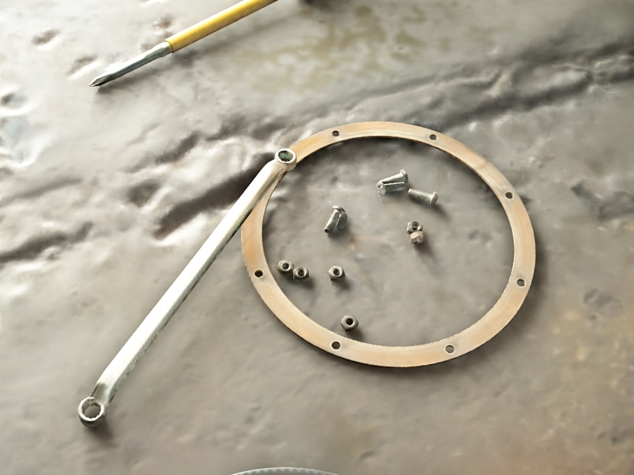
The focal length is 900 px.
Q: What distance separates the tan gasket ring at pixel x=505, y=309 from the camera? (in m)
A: 0.410
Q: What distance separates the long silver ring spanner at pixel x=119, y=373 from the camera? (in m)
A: 0.373
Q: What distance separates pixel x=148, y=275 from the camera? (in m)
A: 0.414
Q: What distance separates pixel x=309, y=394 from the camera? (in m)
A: 0.386
